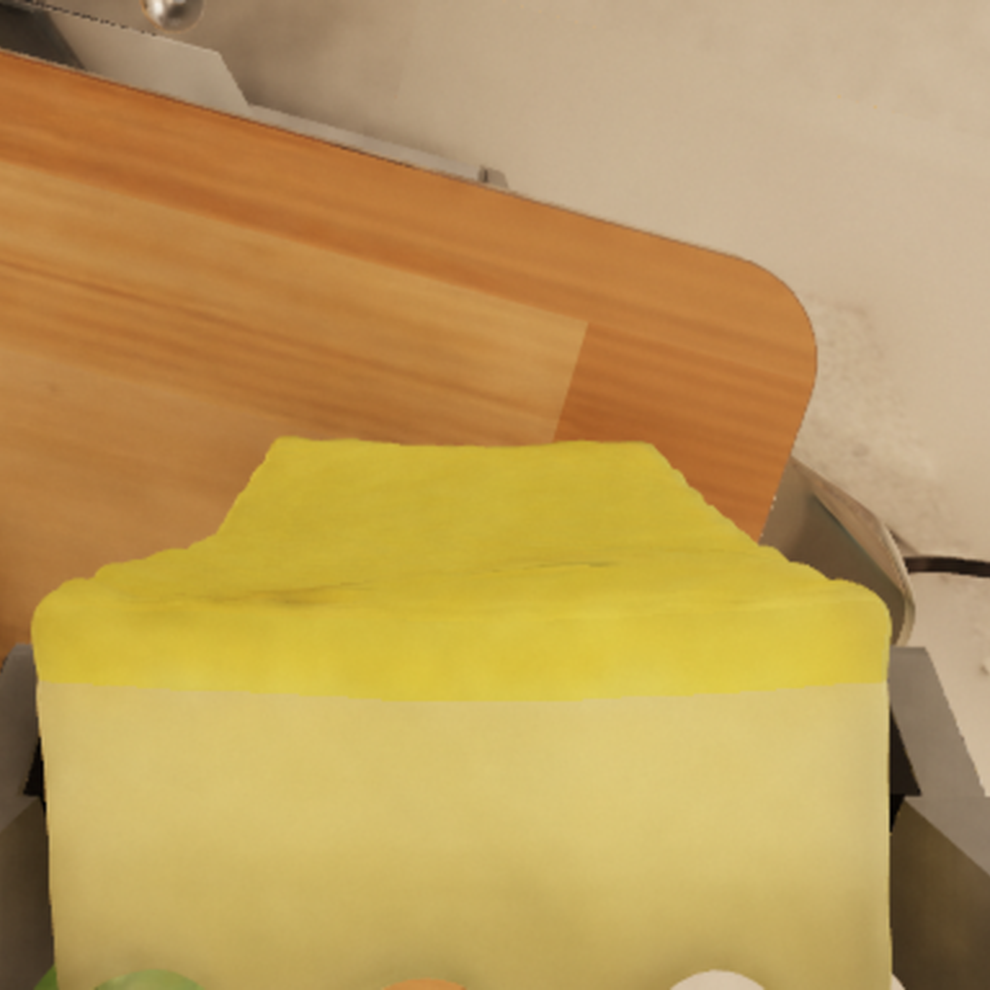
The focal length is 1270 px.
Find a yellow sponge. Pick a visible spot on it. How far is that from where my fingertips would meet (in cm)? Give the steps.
Where the fingertips would meet: at (466, 680), depth ≈ 11.5 cm
Yellow sponge: at (527, 666), depth ≈ 8.2 cm
Forward = object depth − fingertip depth = 8.2 − 11.5 = -3.3 cm
Right of the fingertips ≈ 0.3 cm
Down from the fingertips ≈ -0.6 cm
Total distance = √(forward² + right² + down²) = √((-3.3)² + 0.3² + (-0.6)²) = 3.4 cm
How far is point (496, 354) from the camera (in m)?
0.211
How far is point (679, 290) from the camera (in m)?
0.207
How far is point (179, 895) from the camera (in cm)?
8.6
